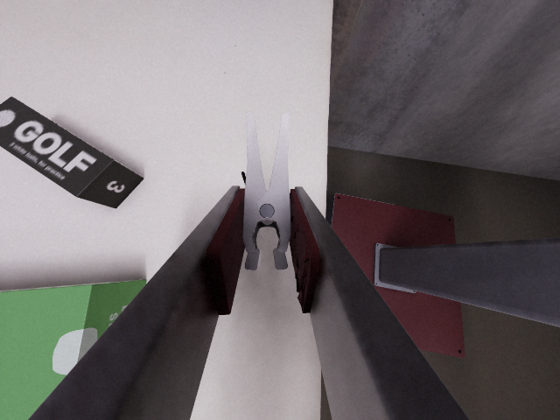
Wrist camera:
### what's the forward distance to the black packet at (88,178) from the fingertips along the gripper's pointing direction
Tell me briefly.
Approximately 7.7 cm.

### closest to fingertips? the point at (200,199) / the point at (95,130)
Answer in a sentence.
It would be the point at (200,199).

### gap between jaw tips and the point at (140,2)? Tell me briefly.
Around 41.4 cm to the point at (140,2).

### In this wrist-cam shot, is the black packet on the left or the right side of the fingers? Tell me briefly.
Left!

